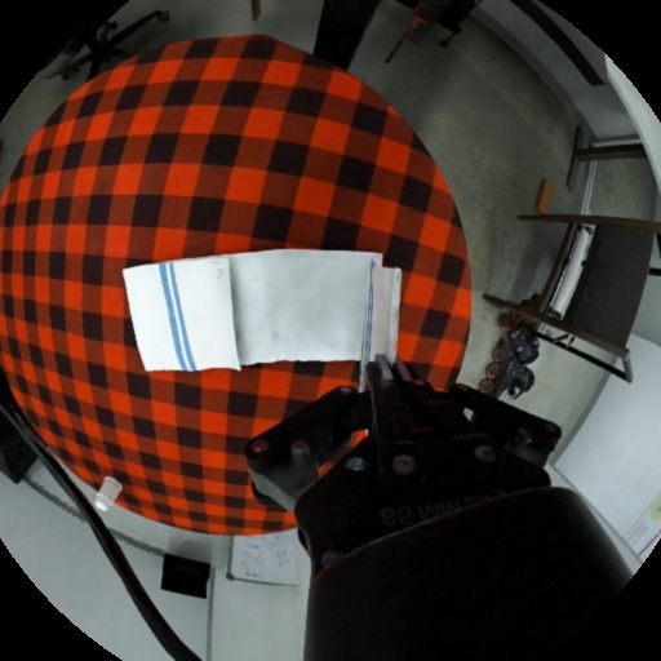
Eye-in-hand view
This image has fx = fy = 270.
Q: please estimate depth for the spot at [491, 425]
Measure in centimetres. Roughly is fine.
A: The distance from the camera to the spot at [491, 425] is 10 cm.
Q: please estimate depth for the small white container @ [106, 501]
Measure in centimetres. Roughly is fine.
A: The distance from the camera to the small white container @ [106, 501] is 31 cm.
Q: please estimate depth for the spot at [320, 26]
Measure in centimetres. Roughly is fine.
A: The distance from the camera to the spot at [320, 26] is 24 cm.
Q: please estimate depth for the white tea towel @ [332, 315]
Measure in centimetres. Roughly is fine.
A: The distance from the camera to the white tea towel @ [332, 315] is 33 cm.
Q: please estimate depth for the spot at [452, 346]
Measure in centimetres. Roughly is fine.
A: The distance from the camera to the spot at [452, 346] is 38 cm.
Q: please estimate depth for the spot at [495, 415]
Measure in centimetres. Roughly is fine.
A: The distance from the camera to the spot at [495, 415] is 10 cm.
